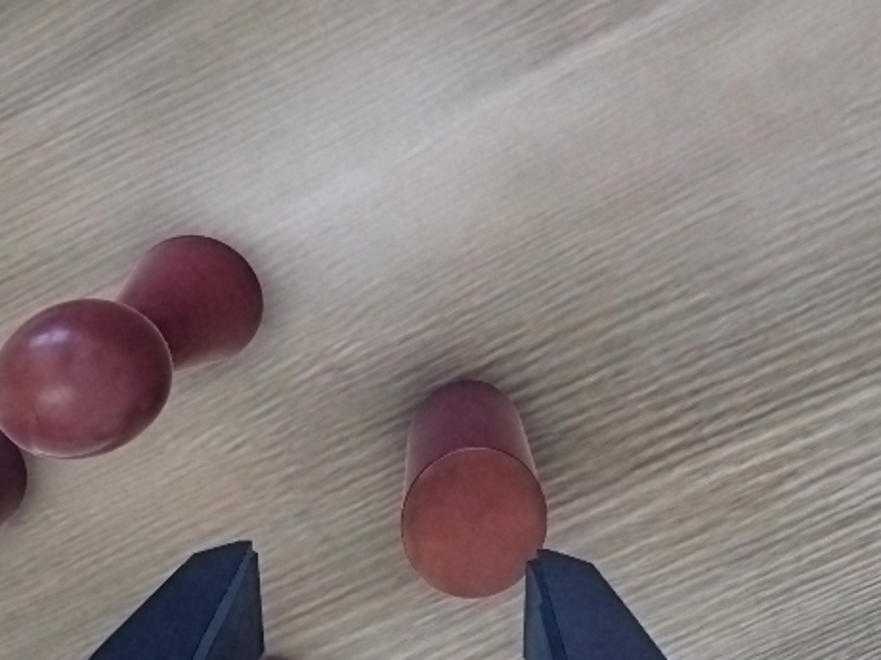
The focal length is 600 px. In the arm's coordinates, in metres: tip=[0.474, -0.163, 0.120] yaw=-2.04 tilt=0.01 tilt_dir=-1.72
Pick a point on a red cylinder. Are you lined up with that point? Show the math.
Red cylinder: pixel (459, 465)
Where the gripper would land: (409, 424)
Gap right in the picture ≈ 0.013 m
Gap up in the picture ≈ 0.010 m, after correcting for the viewing angle (in raw pixels, the point is below the landing spot)
Picture right, in the arm's axes = (cos(yaw), sin(yaw)) = (cos(-2.04), sin(-2.04)) = (-0.452, -0.892)
Picture up, in the arm's axes = (-sin(yaw), cos(yaw)) = (0.892, -0.452)
Move = gap right × picture right + gap up × picture up = 0.013 × (-0.452, -0.892) + 0.010 × (0.892, -0.452) = (0.003, -0.016) m
New position = tip + move = (0.474, -0.163) + (0.003, -0.016) = (0.477, -0.179) m
Distance to move = √(0.003² + (-0.016)²) = 0.016 m
Lined up (within 0.02 m)? 0.016 < 0.02, so yes
